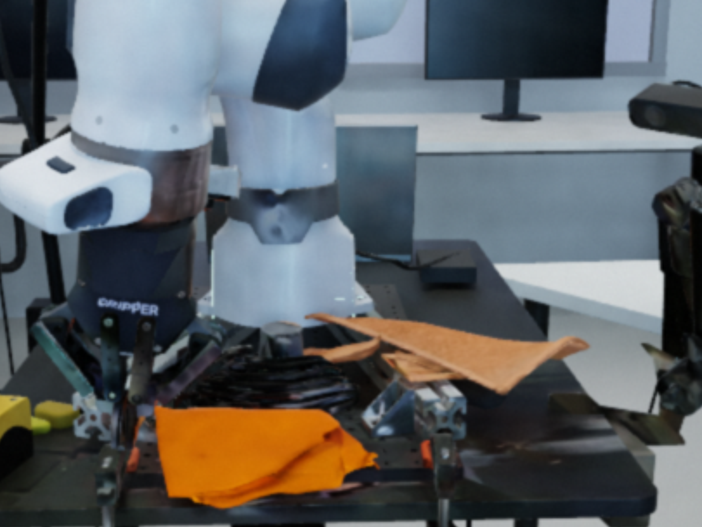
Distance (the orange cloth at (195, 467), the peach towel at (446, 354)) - 10.4 inches
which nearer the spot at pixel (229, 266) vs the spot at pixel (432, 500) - the spot at pixel (432, 500)
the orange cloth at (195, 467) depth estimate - 35.2 inches
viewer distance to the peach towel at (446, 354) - 40.5 inches
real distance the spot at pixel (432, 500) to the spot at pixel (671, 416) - 12.1 inches
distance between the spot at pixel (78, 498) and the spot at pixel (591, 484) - 16.5 inches
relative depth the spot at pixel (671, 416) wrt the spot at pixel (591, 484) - 6.0 inches
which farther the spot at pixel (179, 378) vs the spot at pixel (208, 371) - the spot at pixel (208, 371)
